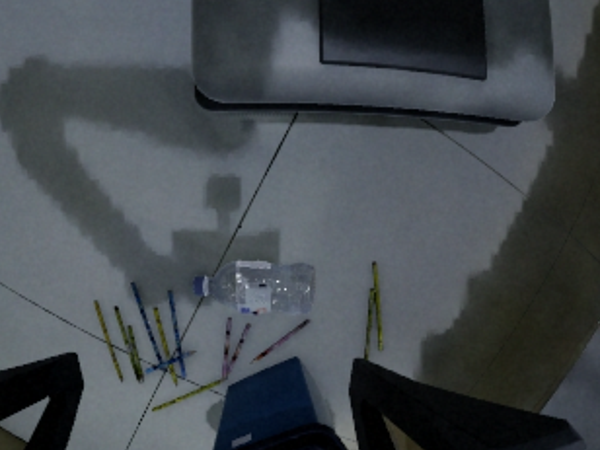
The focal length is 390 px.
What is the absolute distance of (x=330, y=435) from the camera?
46.1cm

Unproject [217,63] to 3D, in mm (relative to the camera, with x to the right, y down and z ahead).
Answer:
(-81, -166, 374)

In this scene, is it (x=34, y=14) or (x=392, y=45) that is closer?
(x=392, y=45)

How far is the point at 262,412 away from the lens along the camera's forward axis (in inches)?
21.84

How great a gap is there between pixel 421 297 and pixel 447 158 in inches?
9.70

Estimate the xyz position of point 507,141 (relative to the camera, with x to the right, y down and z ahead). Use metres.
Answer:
(0.375, -0.149, 0.633)

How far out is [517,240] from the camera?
682mm

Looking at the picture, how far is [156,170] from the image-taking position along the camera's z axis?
57.7 centimetres

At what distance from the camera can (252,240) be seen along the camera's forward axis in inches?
24.49

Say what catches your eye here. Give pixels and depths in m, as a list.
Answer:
- clear plastic bottle (258, 285): 0.585 m

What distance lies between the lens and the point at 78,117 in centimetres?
54.0

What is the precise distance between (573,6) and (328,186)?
0.647m

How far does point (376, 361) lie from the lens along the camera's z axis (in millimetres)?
707

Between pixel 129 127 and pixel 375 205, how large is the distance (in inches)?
16.07

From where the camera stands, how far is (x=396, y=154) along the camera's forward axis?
616 millimetres

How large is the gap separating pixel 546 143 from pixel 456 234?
260 millimetres

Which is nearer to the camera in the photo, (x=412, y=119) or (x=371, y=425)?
(x=371, y=425)

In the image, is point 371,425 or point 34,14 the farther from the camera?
point 34,14
